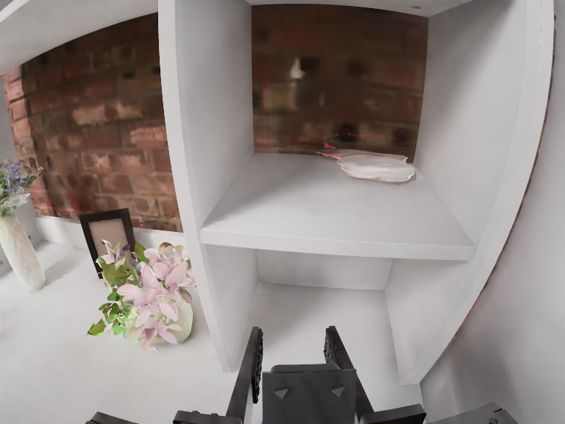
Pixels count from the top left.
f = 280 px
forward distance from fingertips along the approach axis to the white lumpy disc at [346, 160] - 20 cm
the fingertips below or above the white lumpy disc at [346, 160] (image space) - below
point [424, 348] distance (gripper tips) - 22 cm
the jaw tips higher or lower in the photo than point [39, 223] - lower
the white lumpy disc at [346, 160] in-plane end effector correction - 8 cm to the right, then 14 cm up
